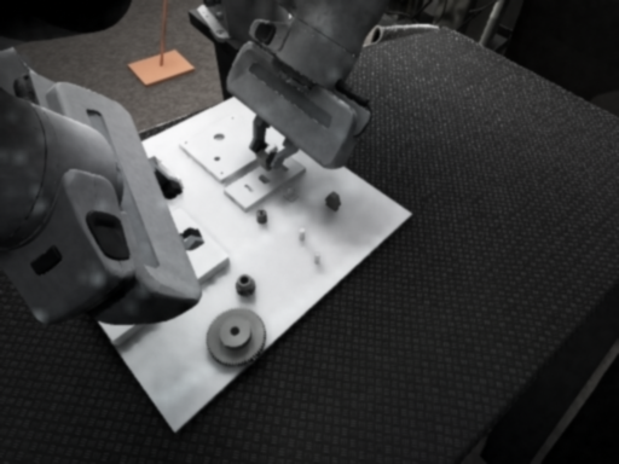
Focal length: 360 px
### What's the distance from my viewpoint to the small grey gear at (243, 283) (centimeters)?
42.6 centimetres.

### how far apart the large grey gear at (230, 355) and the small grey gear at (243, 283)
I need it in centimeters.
8.6 centimetres.

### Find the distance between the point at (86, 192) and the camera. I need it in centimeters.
20.8 centimetres.

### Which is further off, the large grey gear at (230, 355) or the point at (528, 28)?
The point at (528, 28).

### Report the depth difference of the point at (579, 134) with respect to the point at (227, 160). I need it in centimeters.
9.6 centimetres.

